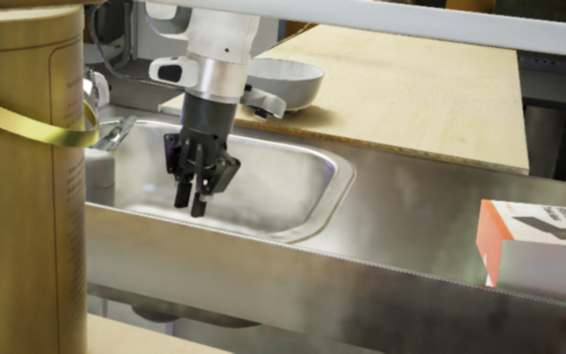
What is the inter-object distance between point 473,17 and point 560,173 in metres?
2.098

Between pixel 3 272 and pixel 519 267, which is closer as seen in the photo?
pixel 3 272

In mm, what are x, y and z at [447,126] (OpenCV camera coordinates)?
(311, -94, 1313)

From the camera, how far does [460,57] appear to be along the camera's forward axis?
201.9cm

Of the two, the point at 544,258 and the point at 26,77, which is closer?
the point at 26,77

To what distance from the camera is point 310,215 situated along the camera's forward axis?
87.6 centimetres

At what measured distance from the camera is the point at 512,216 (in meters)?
0.705

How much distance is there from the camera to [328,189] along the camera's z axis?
37.90 inches

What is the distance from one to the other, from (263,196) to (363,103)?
1.218 feet

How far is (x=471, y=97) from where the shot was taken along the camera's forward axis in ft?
5.109

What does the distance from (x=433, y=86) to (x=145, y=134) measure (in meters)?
0.752

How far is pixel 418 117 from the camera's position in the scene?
1360 millimetres

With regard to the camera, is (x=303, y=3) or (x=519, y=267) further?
(x=519, y=267)

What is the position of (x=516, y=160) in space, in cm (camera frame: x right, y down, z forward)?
(38.8, -2.7, 115.7)

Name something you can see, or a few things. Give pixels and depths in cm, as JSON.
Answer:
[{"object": "tap lever", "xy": [110, 139], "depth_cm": 76.7}]

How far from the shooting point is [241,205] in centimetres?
117.7

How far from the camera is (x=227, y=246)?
66.9 cm

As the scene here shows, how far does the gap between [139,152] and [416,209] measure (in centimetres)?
50.6
